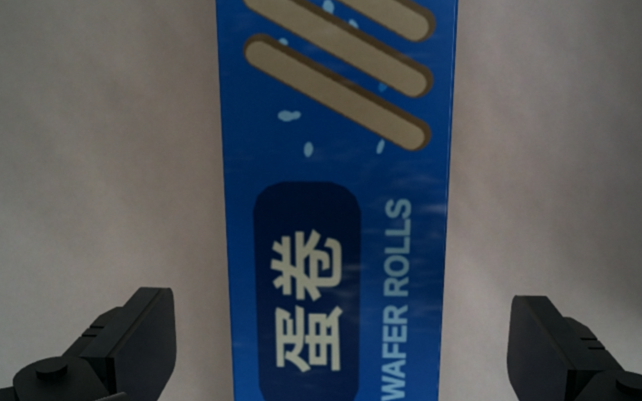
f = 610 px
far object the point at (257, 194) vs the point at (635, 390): The point at (257, 194)
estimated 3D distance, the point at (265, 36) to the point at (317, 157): 1.2 inches
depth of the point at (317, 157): 5.7 inches
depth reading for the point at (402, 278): 6.0 inches
